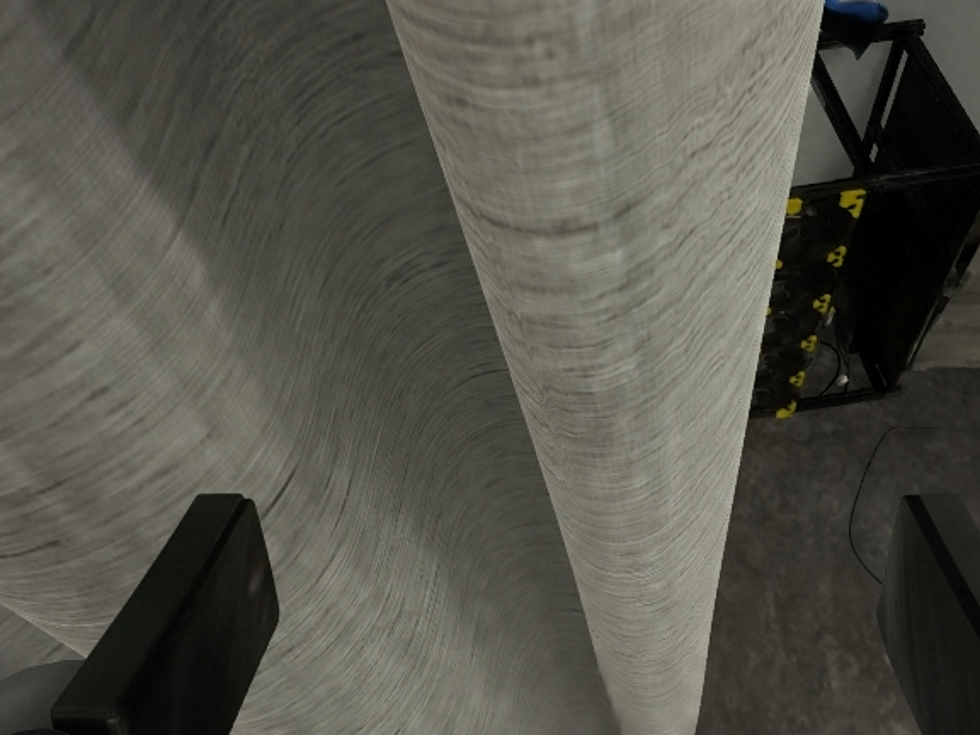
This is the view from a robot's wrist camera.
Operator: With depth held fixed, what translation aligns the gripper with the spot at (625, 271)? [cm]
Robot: 0.7 to the right, 3.0 up
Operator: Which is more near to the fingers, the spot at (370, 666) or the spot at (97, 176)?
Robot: spot at (97, 176)
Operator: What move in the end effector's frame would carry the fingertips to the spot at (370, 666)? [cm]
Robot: 8.3 to the left, 17.8 down, 13.4 forward
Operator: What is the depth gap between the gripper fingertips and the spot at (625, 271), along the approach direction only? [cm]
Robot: 1.6
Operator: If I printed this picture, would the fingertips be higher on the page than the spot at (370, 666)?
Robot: yes
